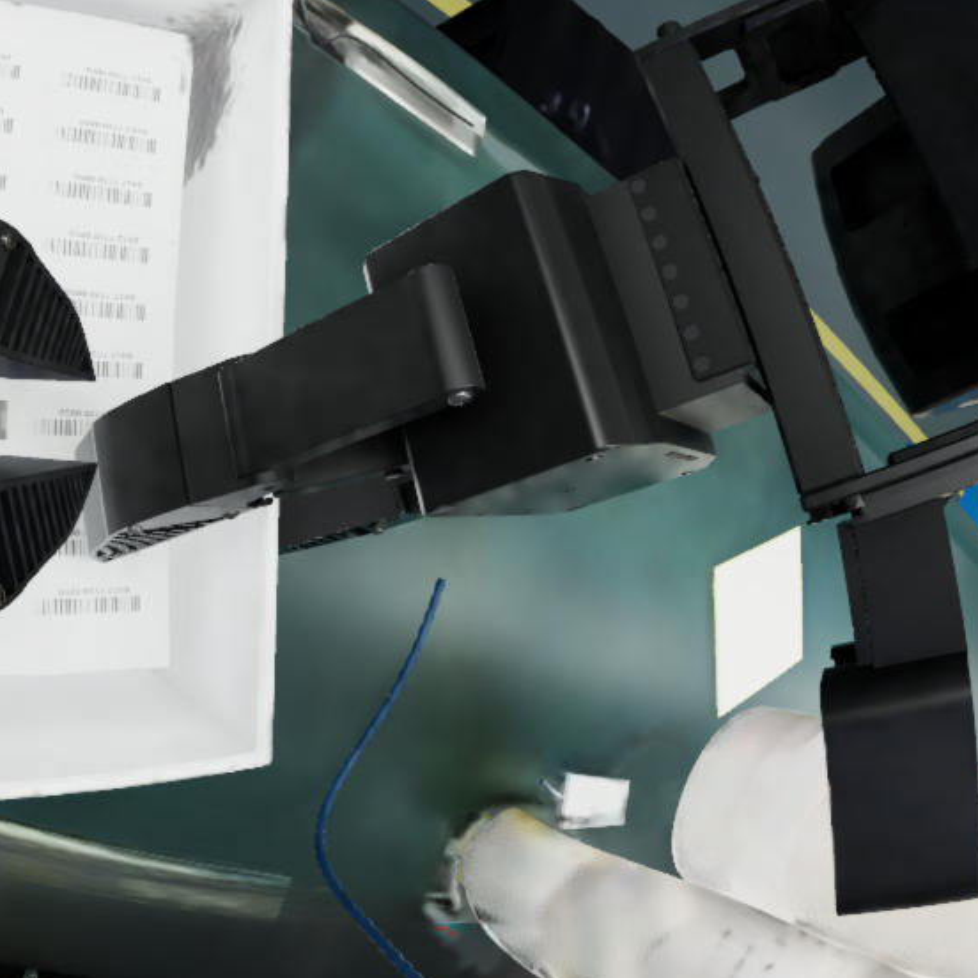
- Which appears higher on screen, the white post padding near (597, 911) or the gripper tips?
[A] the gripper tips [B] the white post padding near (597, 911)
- A
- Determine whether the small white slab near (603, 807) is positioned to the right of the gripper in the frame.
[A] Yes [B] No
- A
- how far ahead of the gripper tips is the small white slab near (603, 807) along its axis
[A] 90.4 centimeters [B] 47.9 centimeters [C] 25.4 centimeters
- C
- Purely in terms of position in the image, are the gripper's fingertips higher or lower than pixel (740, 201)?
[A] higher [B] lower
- B
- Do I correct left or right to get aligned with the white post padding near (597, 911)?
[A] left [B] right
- B
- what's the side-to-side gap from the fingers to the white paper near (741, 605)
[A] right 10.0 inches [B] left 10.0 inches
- A
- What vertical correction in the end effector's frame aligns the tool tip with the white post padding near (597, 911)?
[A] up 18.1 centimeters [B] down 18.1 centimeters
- B
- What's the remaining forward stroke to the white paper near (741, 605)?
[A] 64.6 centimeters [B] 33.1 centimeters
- B
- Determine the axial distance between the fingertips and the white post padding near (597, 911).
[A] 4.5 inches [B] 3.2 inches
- A
